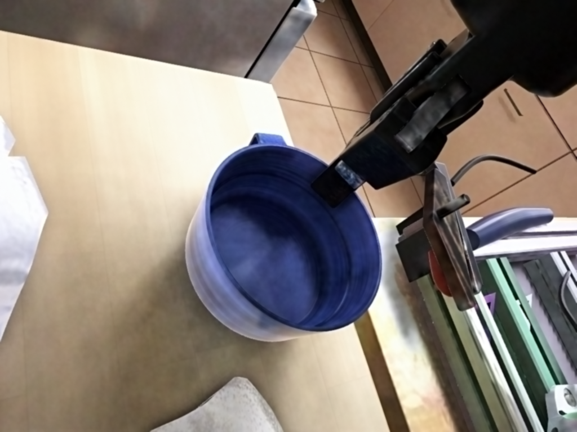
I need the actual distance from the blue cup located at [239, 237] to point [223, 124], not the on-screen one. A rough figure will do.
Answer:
approximately 5 inches
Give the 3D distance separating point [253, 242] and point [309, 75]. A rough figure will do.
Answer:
approximately 76 inches
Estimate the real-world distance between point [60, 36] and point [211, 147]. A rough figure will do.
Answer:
approximately 14 inches
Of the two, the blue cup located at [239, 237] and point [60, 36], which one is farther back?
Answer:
point [60, 36]
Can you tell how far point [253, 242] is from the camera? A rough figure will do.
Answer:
approximately 10 inches
